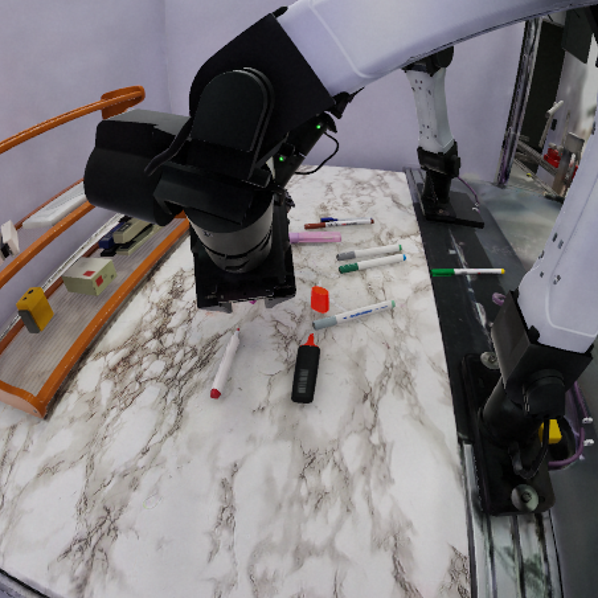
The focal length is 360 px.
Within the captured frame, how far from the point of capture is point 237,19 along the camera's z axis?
2.755ft

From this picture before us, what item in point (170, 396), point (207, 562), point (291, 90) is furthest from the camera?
point (170, 396)

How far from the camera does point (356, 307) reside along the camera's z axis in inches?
19.93

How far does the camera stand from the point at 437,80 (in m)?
0.531

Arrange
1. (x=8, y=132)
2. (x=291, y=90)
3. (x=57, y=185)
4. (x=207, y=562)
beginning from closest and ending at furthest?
1. (x=291, y=90)
2. (x=207, y=562)
3. (x=8, y=132)
4. (x=57, y=185)

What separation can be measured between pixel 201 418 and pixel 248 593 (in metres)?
0.189

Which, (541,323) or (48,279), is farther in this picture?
(48,279)

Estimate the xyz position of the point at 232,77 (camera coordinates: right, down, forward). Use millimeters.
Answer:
(-32, -100, 141)

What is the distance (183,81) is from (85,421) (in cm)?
103.2

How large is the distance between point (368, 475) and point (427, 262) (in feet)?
1.341

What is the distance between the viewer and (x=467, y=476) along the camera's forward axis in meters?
0.298

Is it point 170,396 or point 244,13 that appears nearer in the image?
point 170,396

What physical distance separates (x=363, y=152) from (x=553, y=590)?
1.121m

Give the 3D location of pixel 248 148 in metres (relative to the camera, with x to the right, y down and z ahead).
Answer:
(-0.025, -0.071, 0.162)

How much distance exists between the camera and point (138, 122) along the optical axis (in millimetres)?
188

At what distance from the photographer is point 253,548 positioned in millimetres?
256

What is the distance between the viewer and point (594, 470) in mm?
272

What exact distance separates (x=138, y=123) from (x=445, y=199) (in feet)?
2.382

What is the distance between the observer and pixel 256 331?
0.473 m

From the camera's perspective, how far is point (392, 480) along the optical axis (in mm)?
301

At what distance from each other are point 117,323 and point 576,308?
553 millimetres

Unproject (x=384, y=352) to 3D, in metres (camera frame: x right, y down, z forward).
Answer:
(0.105, 0.066, 0.435)

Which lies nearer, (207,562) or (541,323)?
(541,323)
